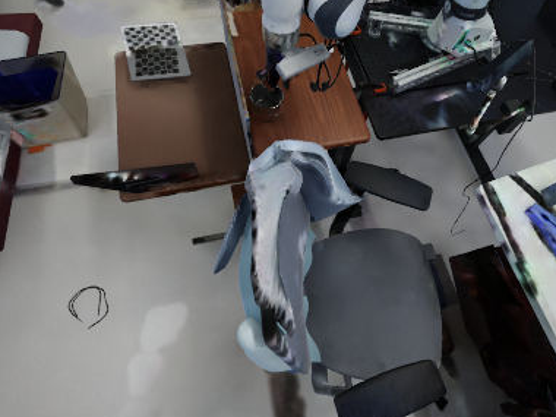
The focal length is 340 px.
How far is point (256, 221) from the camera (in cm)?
59.6
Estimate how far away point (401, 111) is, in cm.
108.5
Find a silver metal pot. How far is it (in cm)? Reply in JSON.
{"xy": [259, 98], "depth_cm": 102.4}
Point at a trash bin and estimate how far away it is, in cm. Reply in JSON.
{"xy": [47, 109], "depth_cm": 159.2}
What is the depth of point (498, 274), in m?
1.361
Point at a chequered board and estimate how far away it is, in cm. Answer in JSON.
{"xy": [147, 46], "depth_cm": 118.9}
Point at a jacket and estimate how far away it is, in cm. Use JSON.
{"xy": [259, 267], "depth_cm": 57.1}
